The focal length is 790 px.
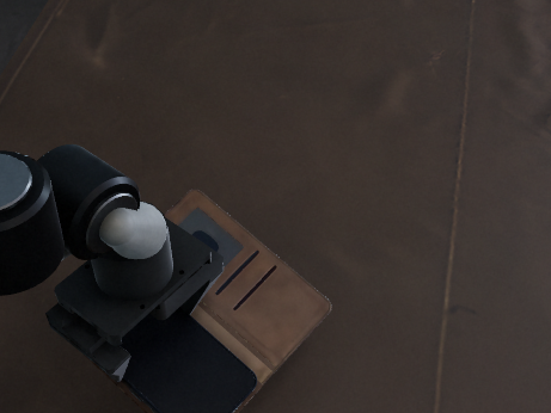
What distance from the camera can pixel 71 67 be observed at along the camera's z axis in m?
1.00

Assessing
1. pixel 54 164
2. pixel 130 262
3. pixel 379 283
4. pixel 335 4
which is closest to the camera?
pixel 54 164

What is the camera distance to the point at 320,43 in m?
1.08

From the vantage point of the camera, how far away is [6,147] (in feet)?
2.98

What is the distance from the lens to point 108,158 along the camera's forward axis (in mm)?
913

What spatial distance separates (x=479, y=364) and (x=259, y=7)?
0.59 meters

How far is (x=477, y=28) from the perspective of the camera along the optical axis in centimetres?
113.2

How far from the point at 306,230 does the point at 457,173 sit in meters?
0.21

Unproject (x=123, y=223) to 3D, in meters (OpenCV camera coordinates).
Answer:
(-0.090, 0.010, 0.465)

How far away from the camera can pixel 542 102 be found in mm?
1046

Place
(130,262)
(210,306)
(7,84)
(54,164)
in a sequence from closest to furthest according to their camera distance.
(54,164) → (130,262) → (210,306) → (7,84)

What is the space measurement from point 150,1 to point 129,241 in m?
0.70

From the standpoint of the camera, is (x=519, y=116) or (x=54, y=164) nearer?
(x=54, y=164)

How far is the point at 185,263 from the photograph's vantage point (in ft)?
1.90

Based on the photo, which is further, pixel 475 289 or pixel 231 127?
pixel 231 127

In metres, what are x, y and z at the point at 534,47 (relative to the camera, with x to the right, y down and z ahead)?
(0.366, -0.225, 1.114)

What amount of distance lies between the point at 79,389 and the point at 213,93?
0.42m

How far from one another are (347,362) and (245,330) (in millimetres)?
148

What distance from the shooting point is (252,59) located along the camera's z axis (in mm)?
1044

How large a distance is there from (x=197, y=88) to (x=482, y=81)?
0.38 m

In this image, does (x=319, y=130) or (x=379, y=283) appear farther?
(x=319, y=130)

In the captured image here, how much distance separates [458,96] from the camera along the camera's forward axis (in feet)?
3.40

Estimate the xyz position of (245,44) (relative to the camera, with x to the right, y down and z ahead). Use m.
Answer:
(-0.040, -0.216, 1.061)
